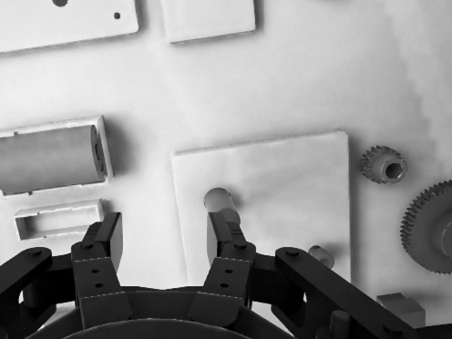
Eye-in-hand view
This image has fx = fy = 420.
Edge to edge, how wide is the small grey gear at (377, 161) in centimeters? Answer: Somewhere near 2.7 centimetres.
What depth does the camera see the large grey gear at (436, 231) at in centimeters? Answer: Maybe 26.5 centimetres.
